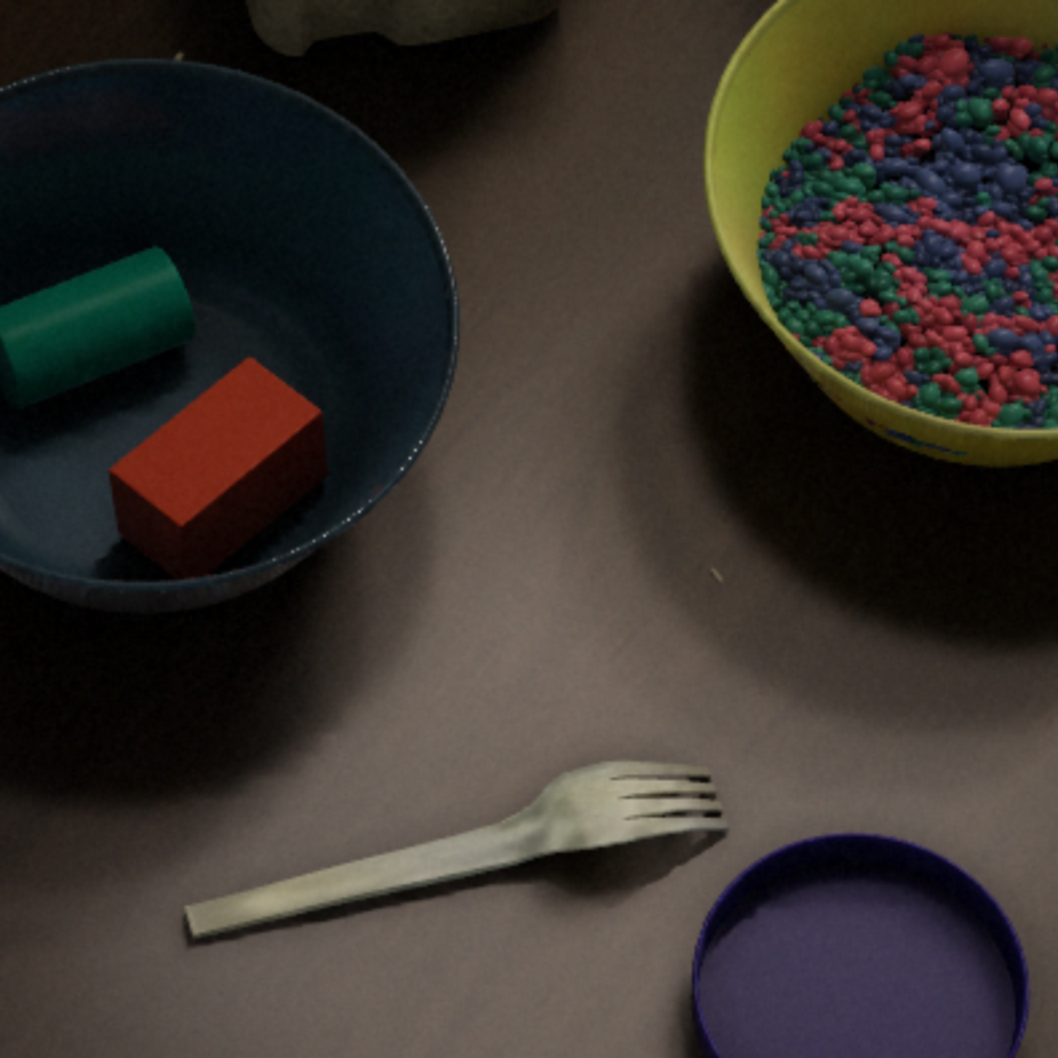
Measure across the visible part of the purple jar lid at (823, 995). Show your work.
Actual span ≈ 9.3 cm
Endpoints: (692, 995), (1028, 995)
Apparent span = 1028 − 692 = 336 px
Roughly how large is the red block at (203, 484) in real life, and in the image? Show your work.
Actual span ≈ 6.5 cm
Endpoints: (131, 543), (307, 400)
Apparent span = √((307 − 131)² + (543 − 400)²) = 227 px
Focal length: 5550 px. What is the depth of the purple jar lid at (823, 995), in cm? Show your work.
Distance = focal length × actual span ÷ apparent span = 5550 × 9.3 ÷ 336 = 153.6 cm
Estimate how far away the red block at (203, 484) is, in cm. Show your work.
Distance = focal length × actual span ÷ apparent span = 5550 × 6.5 ÷ 227 = 158.9 cm
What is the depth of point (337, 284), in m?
1.61
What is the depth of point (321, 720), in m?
1.56
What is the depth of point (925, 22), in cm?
164.3
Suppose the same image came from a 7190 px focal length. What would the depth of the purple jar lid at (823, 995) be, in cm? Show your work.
Distance = focal length × actual span ÷ apparent span = 7190 × 9.3 ÷ 336 = 199.0 cm
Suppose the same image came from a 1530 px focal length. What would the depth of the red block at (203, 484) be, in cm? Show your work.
Distance = focal length × actual span ÷ apparent span = 1530 × 6.5 ÷ 227 = 43.8 cm
